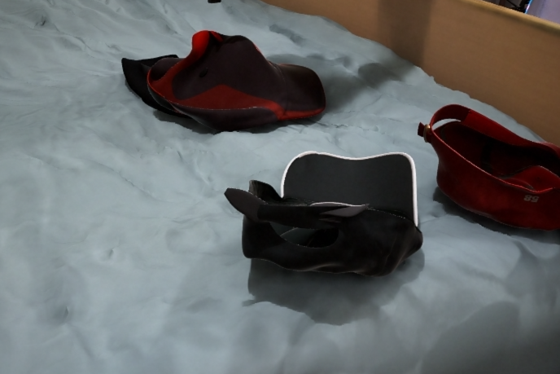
How far does the camera sit from the red cap at (487, 187), in inches? Answer in JSON. Answer: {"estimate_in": 25.3}
Along the viewing direction, how far away is the dark red-trimmed cap at (189, 85), in inches? Answer in JSON. Answer: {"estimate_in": 35.8}
Please tell me how long the dark red-trimmed cap at (189, 85) is. In inches, please. Answer in JSON. Answer: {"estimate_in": 8.7}
